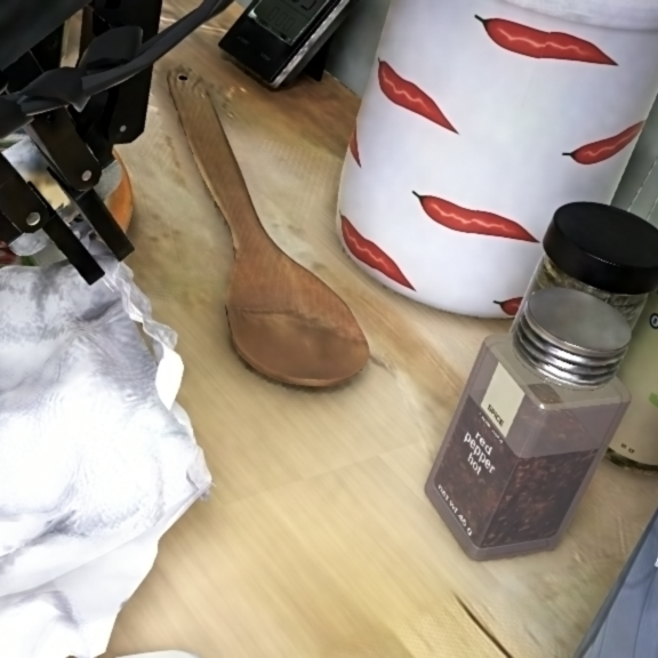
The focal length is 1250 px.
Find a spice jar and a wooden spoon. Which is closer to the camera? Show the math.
Spice jar: pixel (515, 464), depth ≈ 46.7 cm
Wooden spoon: pixel (328, 340), depth ≈ 58.6 cm
Compare the depths: 46.7 < 58.6
Answer: spice jar
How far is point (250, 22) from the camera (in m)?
0.821
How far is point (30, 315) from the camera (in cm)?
50.2
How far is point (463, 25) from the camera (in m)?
0.561
